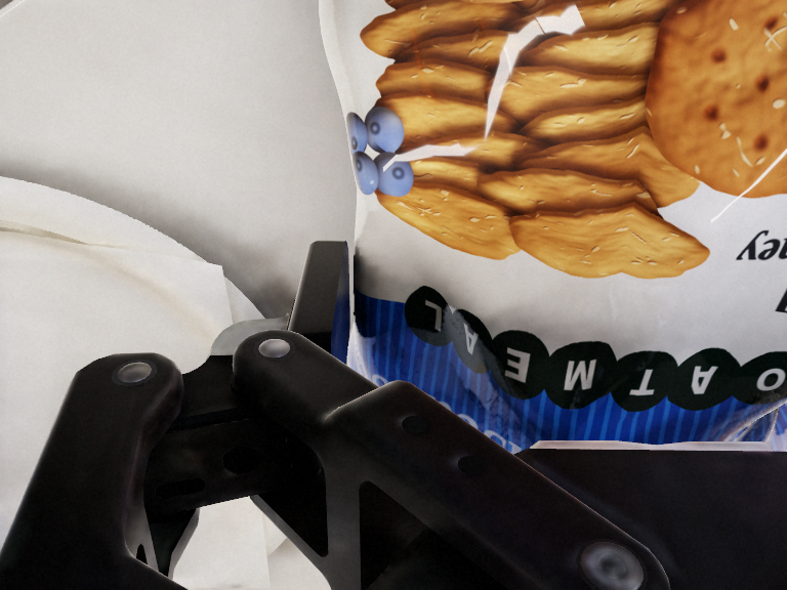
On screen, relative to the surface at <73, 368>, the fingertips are higher.
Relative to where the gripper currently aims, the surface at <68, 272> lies 4.3 inches left and 0.4 inches down.
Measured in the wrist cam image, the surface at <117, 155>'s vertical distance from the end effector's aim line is 0.7 inches up.
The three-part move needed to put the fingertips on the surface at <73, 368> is 4.5 inches left, 1.5 inches down and 0.6 inches forward.
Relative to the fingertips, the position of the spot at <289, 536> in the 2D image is lower.
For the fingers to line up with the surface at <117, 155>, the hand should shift 3.7 inches left.
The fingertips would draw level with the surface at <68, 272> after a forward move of 0.5 inches.
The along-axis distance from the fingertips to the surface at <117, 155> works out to 0.6 inches.
